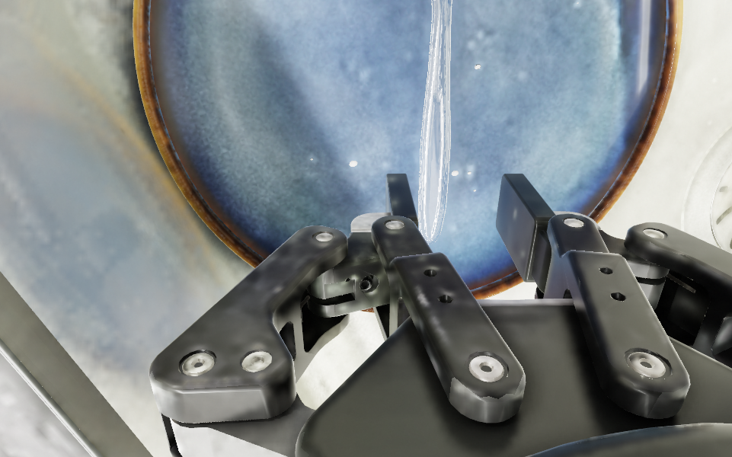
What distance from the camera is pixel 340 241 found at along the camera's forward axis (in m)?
0.119

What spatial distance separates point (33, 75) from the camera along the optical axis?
0.152 metres

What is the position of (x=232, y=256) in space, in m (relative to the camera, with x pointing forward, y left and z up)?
(0.222, 0.061, -0.013)

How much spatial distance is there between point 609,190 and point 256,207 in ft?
0.525

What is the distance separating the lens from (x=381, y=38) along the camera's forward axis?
7.95 inches

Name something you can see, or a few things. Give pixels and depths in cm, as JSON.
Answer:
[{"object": "clear fork", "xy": [433, 132], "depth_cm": 20.5}]

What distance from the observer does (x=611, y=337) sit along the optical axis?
0.080 meters

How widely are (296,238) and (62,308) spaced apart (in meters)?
0.065

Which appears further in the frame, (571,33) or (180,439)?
(571,33)

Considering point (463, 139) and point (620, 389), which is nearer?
point (620, 389)

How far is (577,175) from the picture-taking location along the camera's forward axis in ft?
0.726

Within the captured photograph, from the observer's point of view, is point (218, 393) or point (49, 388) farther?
point (49, 388)

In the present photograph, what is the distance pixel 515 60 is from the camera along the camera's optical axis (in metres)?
0.207

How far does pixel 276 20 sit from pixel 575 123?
138 mm

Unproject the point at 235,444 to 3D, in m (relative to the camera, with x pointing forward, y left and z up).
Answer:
(0.079, 0.021, -0.035)

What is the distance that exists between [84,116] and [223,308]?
0.375 feet

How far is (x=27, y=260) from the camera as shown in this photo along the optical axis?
122 mm

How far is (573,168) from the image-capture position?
0.221 m
